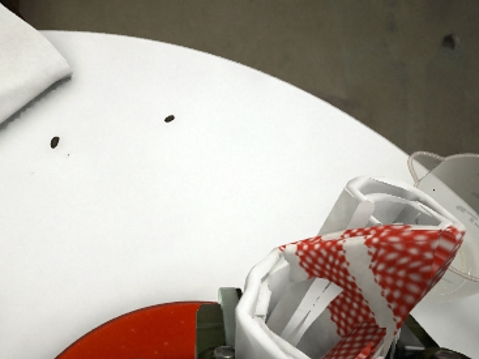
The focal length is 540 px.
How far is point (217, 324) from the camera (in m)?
0.143
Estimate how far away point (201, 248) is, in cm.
40.9
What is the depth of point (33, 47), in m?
0.466
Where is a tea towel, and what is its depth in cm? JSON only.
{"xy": [345, 299], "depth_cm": 11.3}
